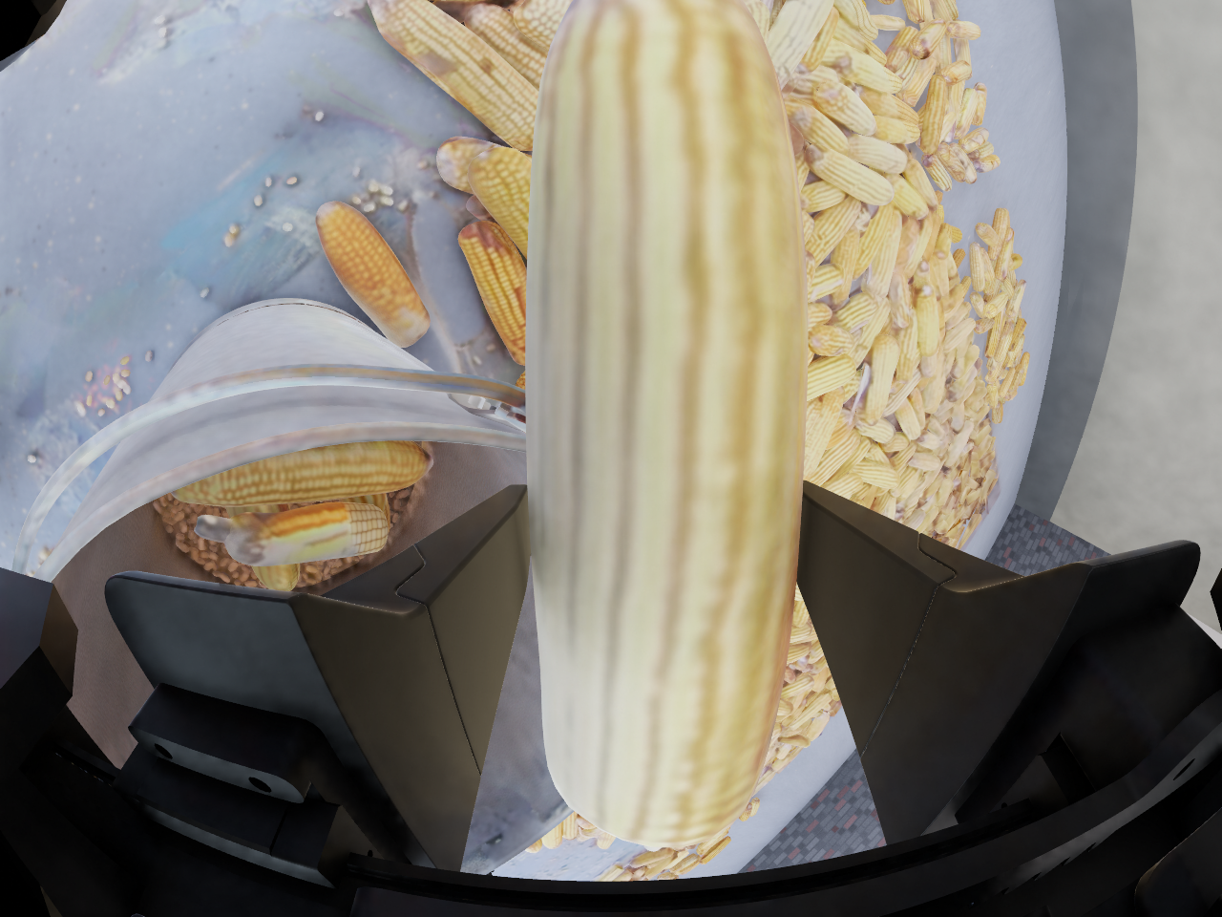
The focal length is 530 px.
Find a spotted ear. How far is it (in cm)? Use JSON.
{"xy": [499, 106], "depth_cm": 37.0}
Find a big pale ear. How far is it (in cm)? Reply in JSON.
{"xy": [653, 535], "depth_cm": 8.1}
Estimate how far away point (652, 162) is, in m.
0.068
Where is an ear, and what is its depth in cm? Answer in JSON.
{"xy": [354, 536], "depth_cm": 38.0}
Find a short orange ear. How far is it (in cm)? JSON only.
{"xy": [398, 306], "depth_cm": 39.9}
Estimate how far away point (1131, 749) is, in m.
0.026
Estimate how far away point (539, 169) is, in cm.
8.1
